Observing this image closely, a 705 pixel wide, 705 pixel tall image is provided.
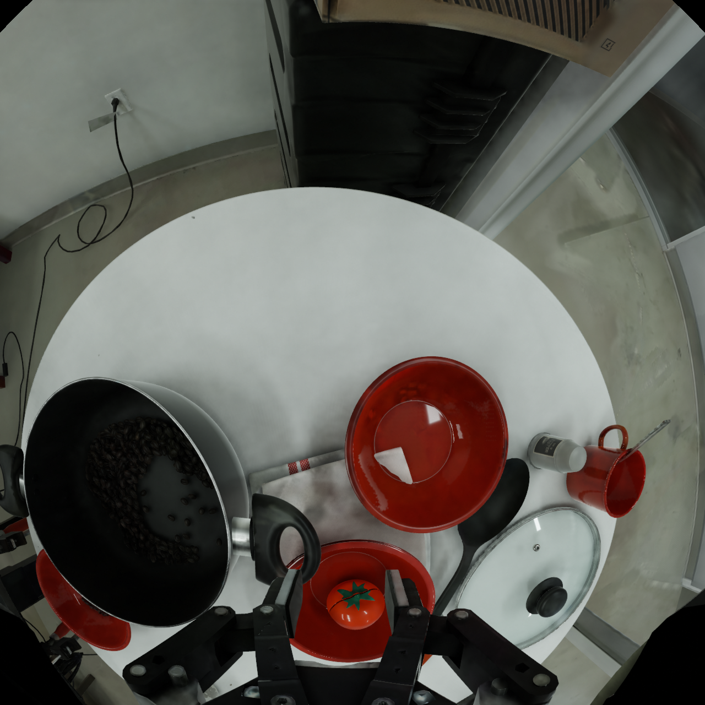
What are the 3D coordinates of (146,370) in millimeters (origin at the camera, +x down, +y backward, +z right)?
(20, -321, -233)

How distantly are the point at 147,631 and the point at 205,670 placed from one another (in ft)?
1.343

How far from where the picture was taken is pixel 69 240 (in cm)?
103.9

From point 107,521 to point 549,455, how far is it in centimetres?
52.9

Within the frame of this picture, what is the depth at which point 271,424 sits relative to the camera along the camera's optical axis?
327 millimetres

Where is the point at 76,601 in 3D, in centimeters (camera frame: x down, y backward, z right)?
(35.5, -24.9, -39.4)

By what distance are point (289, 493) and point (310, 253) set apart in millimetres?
258

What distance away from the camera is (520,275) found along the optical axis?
1.218 feet

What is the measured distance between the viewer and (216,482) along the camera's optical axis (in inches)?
8.60

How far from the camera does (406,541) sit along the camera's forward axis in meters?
0.313

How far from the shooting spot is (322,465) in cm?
31.2

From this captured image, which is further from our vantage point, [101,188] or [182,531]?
[101,188]

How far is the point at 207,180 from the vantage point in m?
1.118

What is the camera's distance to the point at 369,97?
0.346m

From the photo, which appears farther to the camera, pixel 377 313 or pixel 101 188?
pixel 101 188

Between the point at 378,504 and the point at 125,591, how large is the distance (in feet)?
0.986

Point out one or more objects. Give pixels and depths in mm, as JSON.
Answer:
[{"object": "gray shaker", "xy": [568, 461], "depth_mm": 277}, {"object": "red mug", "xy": [621, 481], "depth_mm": 309}, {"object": "red bowl", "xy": [438, 425], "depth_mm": 334}, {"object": "glass pot lid", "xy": [519, 570], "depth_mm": 301}]

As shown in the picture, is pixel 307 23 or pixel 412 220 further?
pixel 412 220
